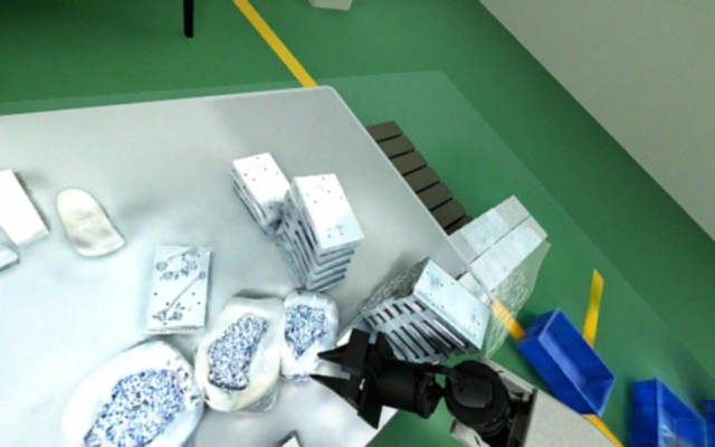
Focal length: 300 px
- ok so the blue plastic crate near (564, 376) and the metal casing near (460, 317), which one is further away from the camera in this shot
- the blue plastic crate
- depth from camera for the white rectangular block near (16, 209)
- 45.0 cm
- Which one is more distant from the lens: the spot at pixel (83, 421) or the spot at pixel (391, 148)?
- the spot at pixel (391, 148)
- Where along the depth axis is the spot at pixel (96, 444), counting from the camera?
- 34.9 cm
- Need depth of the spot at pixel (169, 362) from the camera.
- 40.2 cm
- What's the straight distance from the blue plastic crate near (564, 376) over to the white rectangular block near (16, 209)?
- 221.9 cm
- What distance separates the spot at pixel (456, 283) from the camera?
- 50.8 cm
